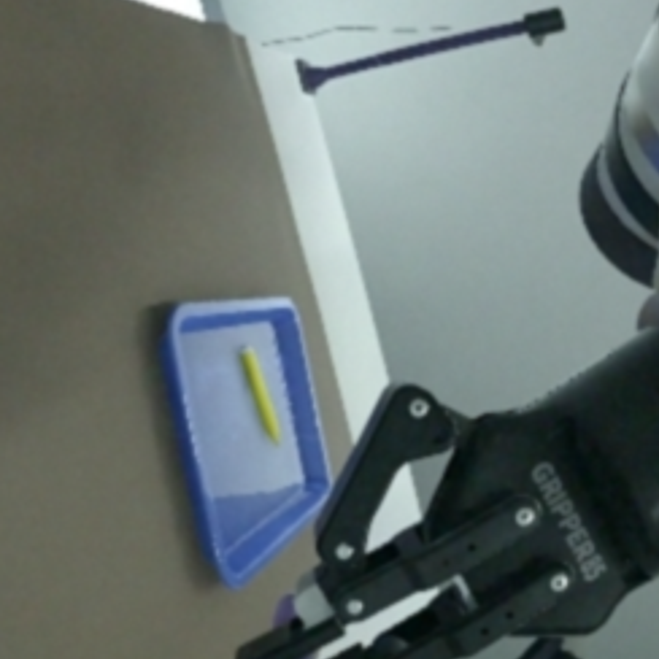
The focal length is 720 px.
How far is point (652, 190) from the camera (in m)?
0.278
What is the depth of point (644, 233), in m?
0.306
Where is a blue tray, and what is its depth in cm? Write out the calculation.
Location: (260, 487)
Endpoints: (222, 300), (273, 556)
Span in pixels = √((273 − 222)² + (556 − 300)²) = 261 px
Actual span ≈ 26.3 cm
Depth = focal length × actual span ÷ span in pixels = 720 × 26.3 ÷ 261 = 72.6 cm
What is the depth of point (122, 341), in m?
0.583
